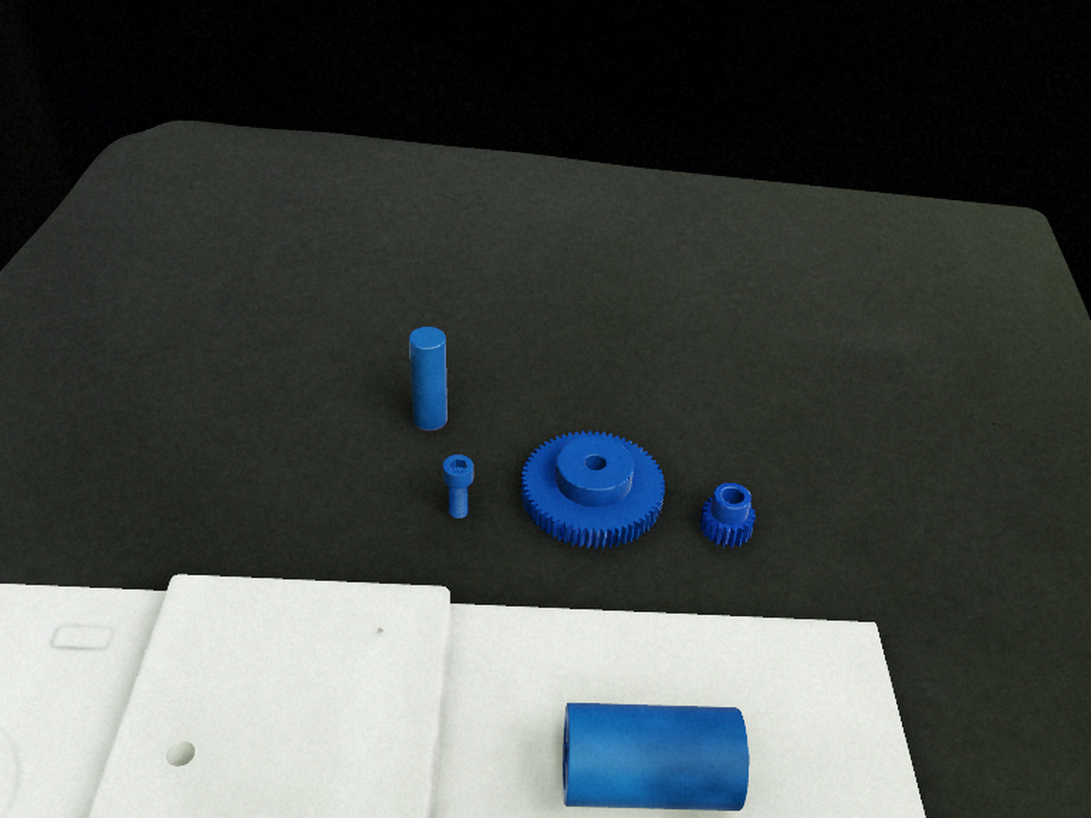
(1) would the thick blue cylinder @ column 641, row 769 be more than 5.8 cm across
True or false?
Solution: False
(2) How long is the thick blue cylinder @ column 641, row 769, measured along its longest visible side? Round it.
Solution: About 6 cm
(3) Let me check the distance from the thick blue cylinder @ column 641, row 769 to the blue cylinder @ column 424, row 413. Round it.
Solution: About 21 cm
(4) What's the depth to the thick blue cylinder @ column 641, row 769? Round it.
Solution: About 35 cm
